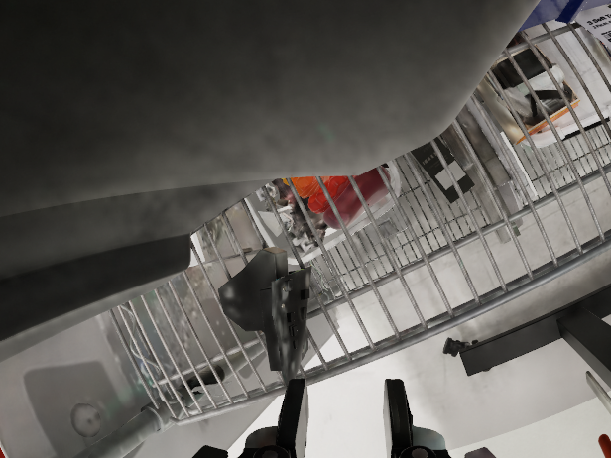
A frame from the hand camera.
Operator: What's the move from fingertips to the dark grey bracket at column 261, row 281, per gripper axis? Answer in a sentence.
Robot: Measured from the fingertips in the gripper frame, the dark grey bracket at column 261, row 281 lies 0.059 metres left, 0.007 metres up and 0.104 metres forward.
Operator: In tool terms, how much left/right and up/down until the tool tip points at point column 404, row 134? Answer in a sentence.
Robot: To face point column 404, row 134 head-on, the hand should translate 0.025 metres right and 0.105 metres up.
Operator: Exercise: find the lateral displacement from the fingertips to point column 393, row 336. Answer in a sentence.
Robot: The left-right offset of point column 393, row 336 with respect to the end effector is 0.035 metres right.
Operator: From the fingertips, how far forward (along the gripper axis) is point column 393, row 336? Answer in a sentence.
Robot: The remaining forward travel before the fingers are even with point column 393, row 336 is 0.110 metres.
